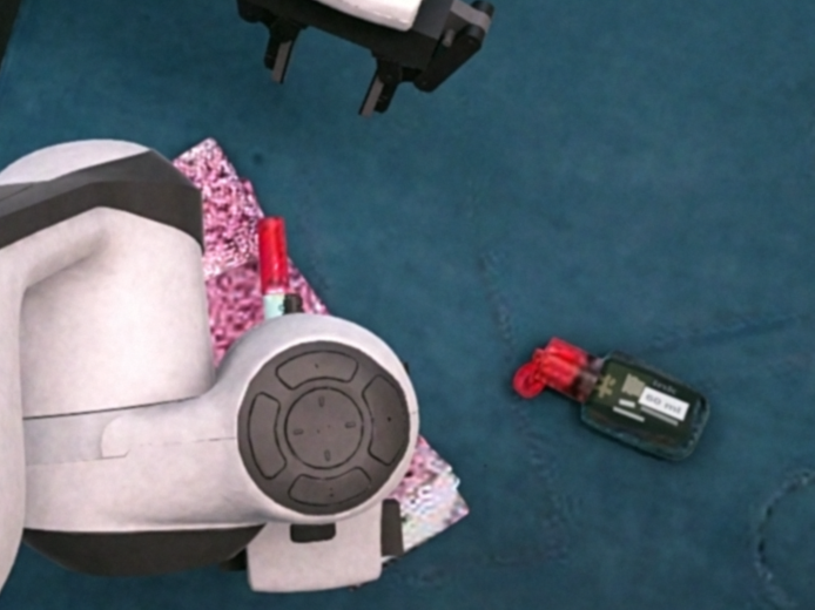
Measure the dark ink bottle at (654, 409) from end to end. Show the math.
Real size ≈ 7.0 cm
Edges: (595, 382), (702, 432)
Size in the image = √((702 - 595)² + (432 - 382)²) = 118 px
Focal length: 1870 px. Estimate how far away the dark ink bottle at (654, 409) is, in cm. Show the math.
Distance = focal length × real size / size in the image = 1870 × 7.0 / 118 = 110.9 cm
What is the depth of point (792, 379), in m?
1.158
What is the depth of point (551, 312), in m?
1.157
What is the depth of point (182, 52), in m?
1.174
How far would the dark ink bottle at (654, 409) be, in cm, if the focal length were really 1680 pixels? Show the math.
Distance = focal length × real size / size in the image = 1680 × 7.0 / 118 = 99.7 cm
